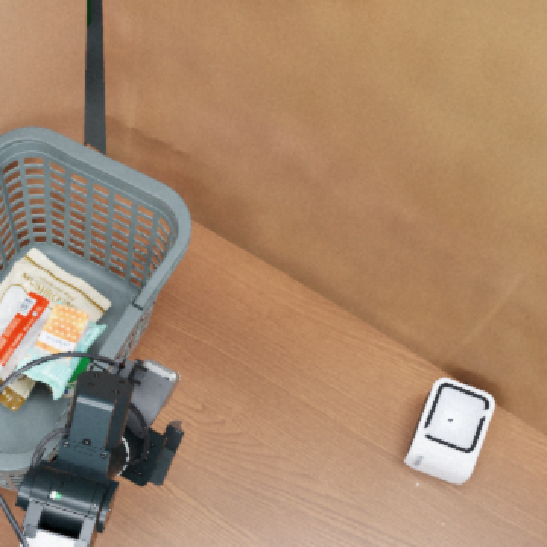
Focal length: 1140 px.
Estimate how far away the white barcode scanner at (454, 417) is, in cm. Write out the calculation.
Real span ≈ 13.3 cm
Edges: (434, 475), (466, 385)
Span in pixels = sqrt((466 - 434)^2 + (475 - 385)^2) = 96 px
Depth = focal length * real span / span in pixels = 1140 * 13.3 / 96 = 157.9 cm
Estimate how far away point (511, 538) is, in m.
1.548
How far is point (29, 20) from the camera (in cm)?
141.3
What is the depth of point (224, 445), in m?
1.609
